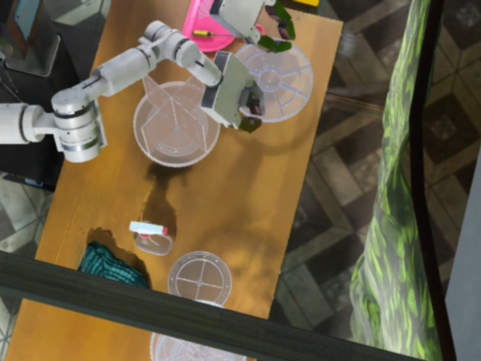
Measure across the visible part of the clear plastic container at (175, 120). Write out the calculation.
True span ≈ 23.3 cm
Edge pixels: (175, 81), (177, 166)
Apparent span = √((177 − 175)² + (166 − 81)²) = 85 px
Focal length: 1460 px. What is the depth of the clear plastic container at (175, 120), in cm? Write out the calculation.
Distance = focal length × true span ÷ apparent span = 1460 × 23.3 ÷ 85 = 400.2 cm
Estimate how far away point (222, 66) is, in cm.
360.8
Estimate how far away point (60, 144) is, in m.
3.374
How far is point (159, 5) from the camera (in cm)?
401.5
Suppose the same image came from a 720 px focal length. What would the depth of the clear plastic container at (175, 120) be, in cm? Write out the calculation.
Distance = focal length × true span ÷ apparent span = 720 × 23.3 ÷ 85 = 197.4 cm
